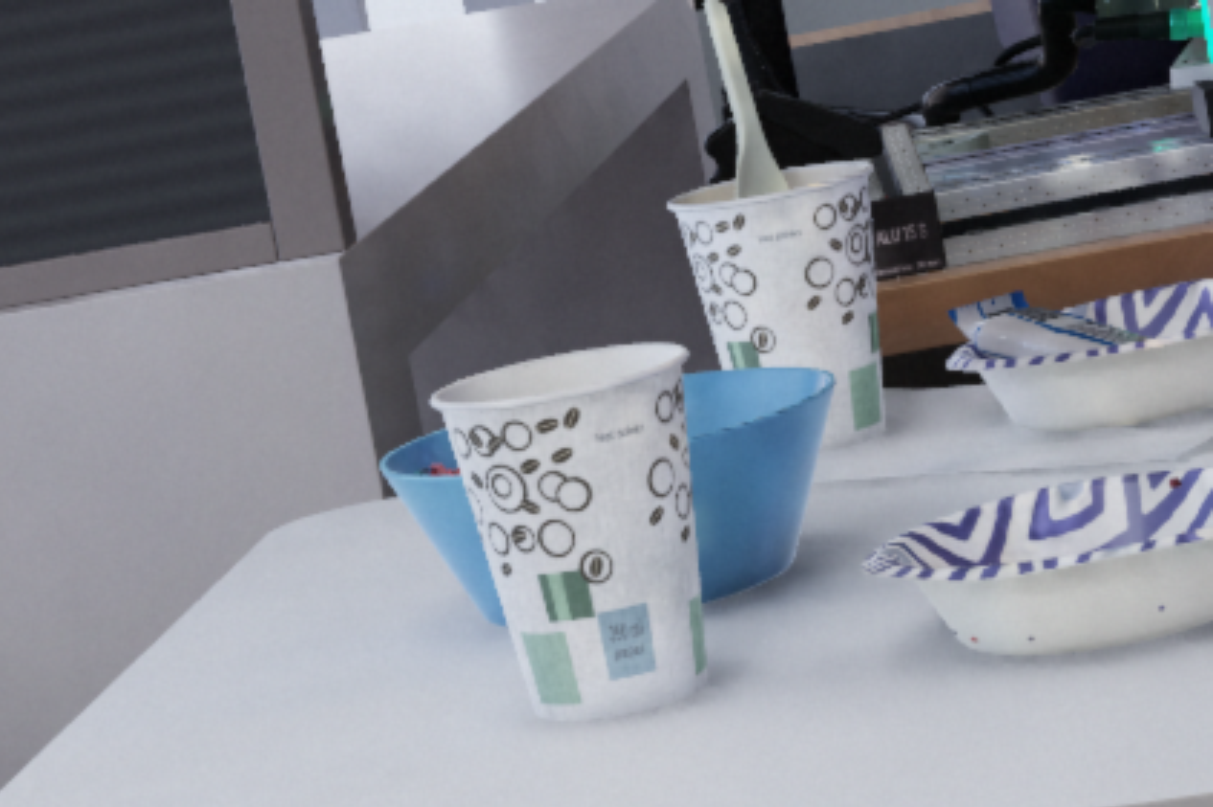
Edge to edge, the paper cup @ 596,555 spans 7 centimeters.
The depth at the paper @ 961,435 is 203 centimeters.
